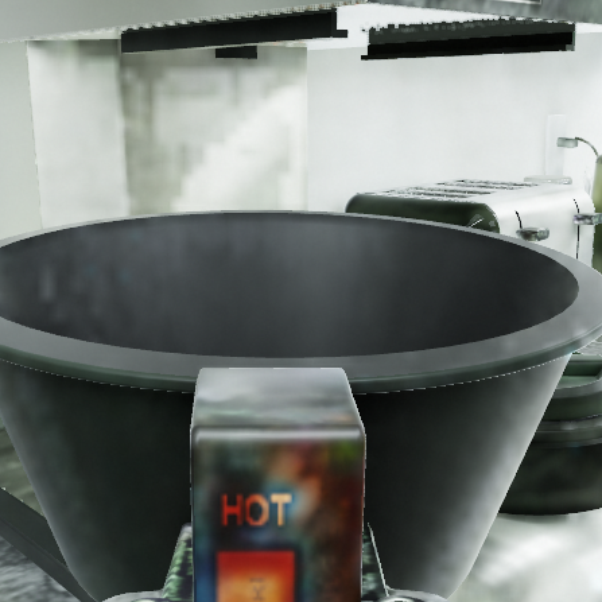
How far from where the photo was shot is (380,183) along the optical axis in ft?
3.841

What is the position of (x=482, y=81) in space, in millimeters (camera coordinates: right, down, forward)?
(293, -354, 1317)

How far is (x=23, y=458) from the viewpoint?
7.65 inches

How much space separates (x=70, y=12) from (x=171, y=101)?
3.33 inches

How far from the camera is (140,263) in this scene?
0.290 meters

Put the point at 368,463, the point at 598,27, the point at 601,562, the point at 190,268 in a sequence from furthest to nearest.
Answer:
the point at 598,27 > the point at 601,562 > the point at 190,268 > the point at 368,463

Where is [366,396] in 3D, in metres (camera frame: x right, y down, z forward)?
(0.012, 0.018, 0.152)

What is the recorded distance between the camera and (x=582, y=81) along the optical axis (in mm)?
1557

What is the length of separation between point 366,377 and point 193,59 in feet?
1.214

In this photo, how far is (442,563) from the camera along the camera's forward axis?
194 mm

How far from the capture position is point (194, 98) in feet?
1.566

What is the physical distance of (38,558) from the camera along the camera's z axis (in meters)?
0.543

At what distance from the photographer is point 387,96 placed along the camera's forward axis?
1.151m

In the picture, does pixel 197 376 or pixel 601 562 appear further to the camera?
pixel 601 562

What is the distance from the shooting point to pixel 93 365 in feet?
0.482

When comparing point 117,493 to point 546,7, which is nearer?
point 117,493

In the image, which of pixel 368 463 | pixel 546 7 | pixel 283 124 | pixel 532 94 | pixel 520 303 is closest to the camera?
pixel 368 463

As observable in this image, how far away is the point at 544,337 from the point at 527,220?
2.748ft

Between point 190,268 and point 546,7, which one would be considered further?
point 546,7

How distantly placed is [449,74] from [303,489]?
1.208 meters

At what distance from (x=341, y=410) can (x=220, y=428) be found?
2.0 cm

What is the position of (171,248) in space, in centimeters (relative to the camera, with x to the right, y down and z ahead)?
(-4.8, -1.9, 29.7)

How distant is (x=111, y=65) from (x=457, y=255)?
0.820ft
